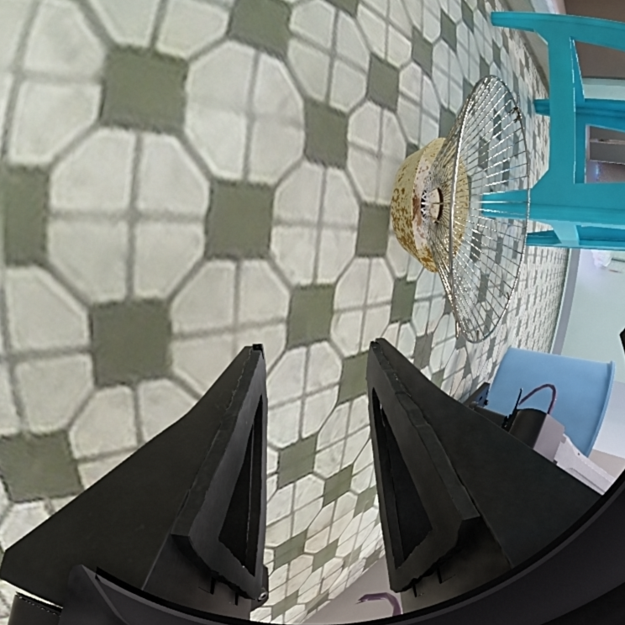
> Give me the depth of the wire fan guard seen at [436, 182]. Tell me briefly.
The camera is 276 mm from the wire fan guard seen at [436, 182].
> I want the depth gap: how far behind pixel [112, 611] is pixel [251, 454]? Tell me briefly.
Around 75 mm, I think.
> Estimate how far from the lens pixel [569, 437] is. Tell me briefly.
It's roughly 570 mm from the lens.
> Can you tell how far pixel [596, 104] is from the camera? Tell me briefly.
Roughly 502 mm.
> What distance separates pixel [588, 383] from the camera? Tell me briefly.
It's 577 mm away.
> Compute the depth of pixel [477, 418] in camera coordinates. Tell me briefly.
About 56 mm.
> 400 mm — is pixel [583, 408] closer than that to the camera?
no
> Distance from pixel [596, 104] to pixel [569, 437]? Tell me briefly.
Roughly 686 mm in a straight line.
